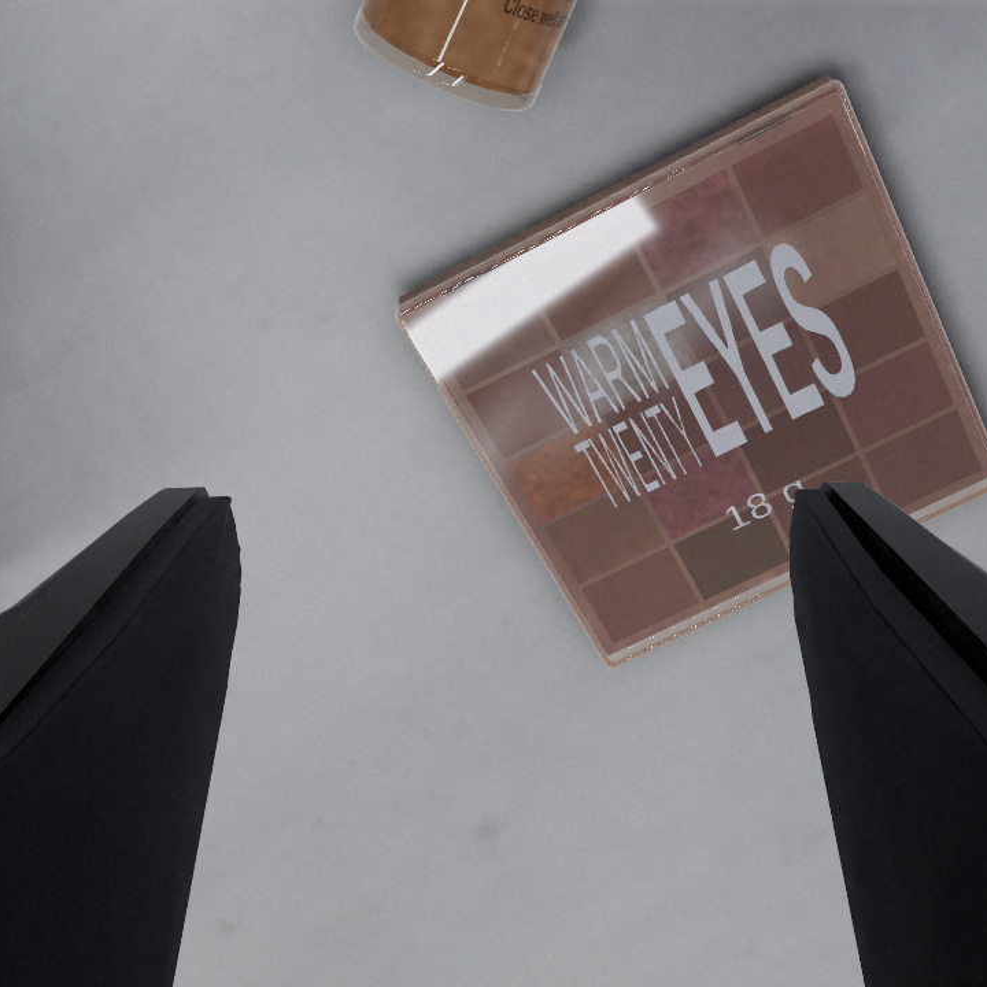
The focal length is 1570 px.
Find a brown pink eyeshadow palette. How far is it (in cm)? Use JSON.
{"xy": [742, 357], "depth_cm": 34.5}
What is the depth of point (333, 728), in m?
0.40
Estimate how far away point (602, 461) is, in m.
0.35
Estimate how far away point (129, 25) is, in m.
0.31
